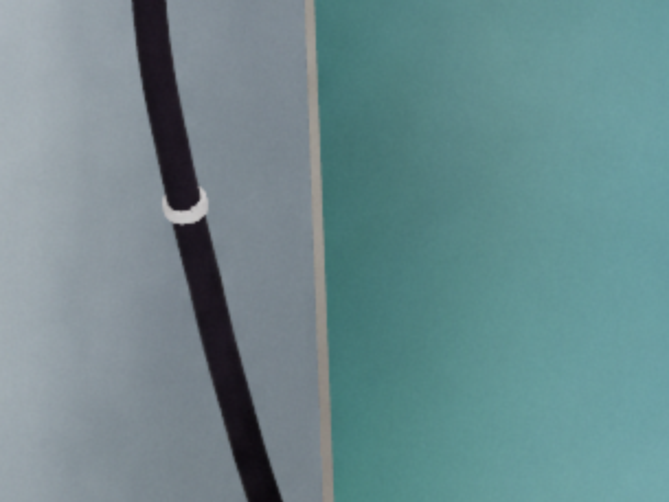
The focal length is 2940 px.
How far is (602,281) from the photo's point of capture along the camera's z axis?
0.428 m

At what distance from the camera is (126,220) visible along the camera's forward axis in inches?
55.70

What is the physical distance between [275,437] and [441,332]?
91.6 centimetres

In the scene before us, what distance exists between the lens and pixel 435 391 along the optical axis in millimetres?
415

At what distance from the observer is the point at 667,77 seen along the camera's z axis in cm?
45.4

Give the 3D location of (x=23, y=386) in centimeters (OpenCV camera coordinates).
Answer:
(-14.3, 6.3, 135.0)

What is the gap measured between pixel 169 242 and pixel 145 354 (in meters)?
0.068

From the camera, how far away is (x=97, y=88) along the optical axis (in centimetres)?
146.9

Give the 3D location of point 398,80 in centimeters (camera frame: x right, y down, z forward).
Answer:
(1.0, -2.6, 45.3)

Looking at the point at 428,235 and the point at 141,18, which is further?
the point at 141,18

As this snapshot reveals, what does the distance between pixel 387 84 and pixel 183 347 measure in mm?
919

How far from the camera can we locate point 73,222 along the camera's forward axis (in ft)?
4.637

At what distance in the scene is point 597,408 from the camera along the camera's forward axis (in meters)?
0.414

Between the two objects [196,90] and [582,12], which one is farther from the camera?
[196,90]

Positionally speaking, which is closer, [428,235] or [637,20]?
[428,235]

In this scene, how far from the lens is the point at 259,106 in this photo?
4.800 ft

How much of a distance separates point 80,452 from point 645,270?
91.6 cm
